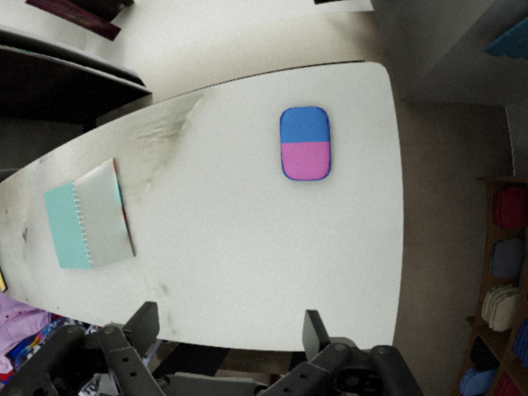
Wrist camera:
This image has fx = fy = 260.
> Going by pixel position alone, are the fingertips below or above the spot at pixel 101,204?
below
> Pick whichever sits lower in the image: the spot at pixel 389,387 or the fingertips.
the spot at pixel 389,387
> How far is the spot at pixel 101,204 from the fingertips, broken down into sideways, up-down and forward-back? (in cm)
26.0 centimetres left, then 5.7 centimetres up, then 25.7 centimetres forward
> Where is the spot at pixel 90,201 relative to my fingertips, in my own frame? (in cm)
29.1 centimetres left, then 6.4 centimetres up, then 26.5 centimetres forward
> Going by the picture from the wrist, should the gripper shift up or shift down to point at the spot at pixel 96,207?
up
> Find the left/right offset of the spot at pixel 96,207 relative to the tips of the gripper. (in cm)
27.3 centimetres left
